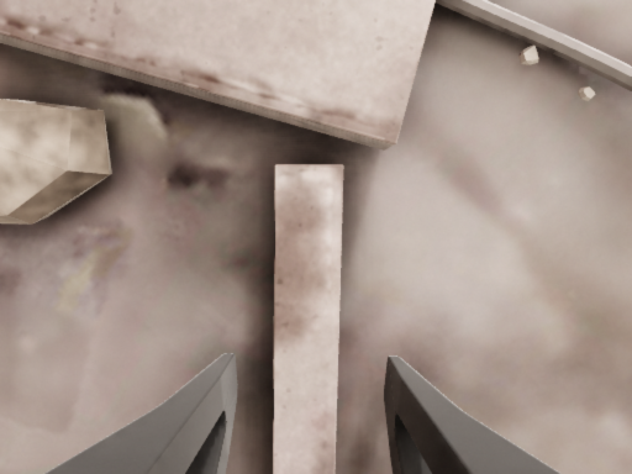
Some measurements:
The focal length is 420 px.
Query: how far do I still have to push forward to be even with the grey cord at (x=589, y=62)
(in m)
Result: Approx. 0.023 metres.
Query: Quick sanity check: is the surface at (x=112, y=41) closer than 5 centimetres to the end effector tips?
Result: no
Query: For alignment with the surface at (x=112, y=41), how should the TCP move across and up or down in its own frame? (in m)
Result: It's 0.042 metres to the left and 0.082 metres up in the gripper's frame.
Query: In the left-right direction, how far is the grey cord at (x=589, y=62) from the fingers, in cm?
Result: 7.0 centimetres to the right.
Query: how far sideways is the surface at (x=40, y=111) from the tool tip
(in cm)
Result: Should be 6.3 centimetres to the left.
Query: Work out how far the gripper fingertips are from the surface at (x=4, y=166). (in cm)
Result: Something like 9.1 centimetres.
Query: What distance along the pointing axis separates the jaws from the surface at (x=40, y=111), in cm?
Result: 1.1 centimetres in the pointing direction.
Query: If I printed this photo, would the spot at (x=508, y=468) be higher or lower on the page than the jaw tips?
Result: In the photo, the spot at (x=508, y=468) appears lower than the jaw tips.
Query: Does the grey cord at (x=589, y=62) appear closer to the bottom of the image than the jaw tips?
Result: No.
